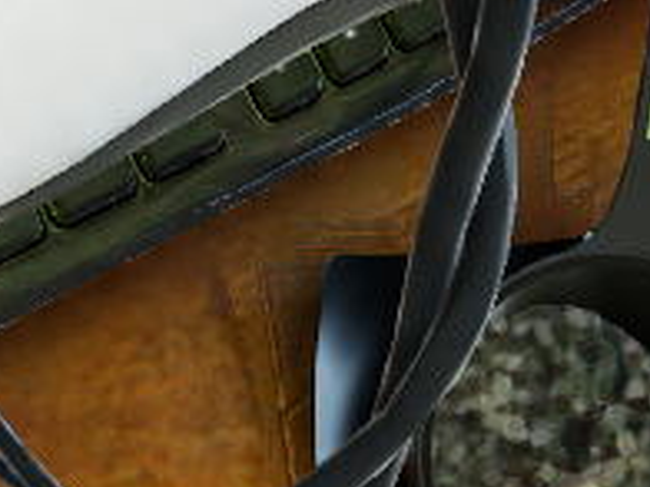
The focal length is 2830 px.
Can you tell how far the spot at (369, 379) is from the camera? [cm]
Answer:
63.3 centimetres
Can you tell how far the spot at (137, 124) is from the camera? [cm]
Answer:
26.4 centimetres
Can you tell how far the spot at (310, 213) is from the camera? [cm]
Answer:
65.0 centimetres
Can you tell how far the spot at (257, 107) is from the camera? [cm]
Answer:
63.5 centimetres
